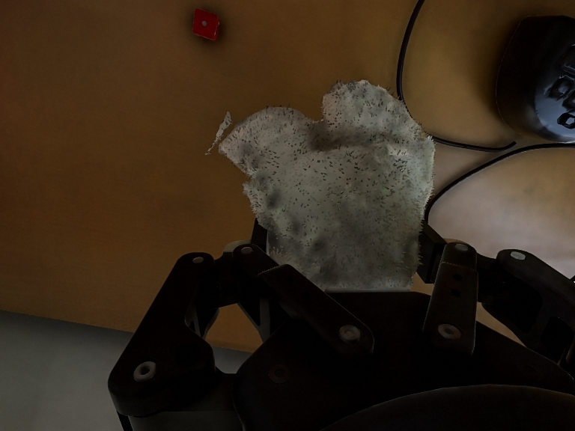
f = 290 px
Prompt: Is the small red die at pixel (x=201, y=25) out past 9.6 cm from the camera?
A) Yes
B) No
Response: A

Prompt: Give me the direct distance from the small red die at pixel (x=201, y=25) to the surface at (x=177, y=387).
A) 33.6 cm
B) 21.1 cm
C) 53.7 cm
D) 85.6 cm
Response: B

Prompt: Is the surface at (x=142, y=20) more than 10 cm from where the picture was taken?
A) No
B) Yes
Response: B

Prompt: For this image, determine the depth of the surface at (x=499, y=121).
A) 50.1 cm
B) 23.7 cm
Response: B

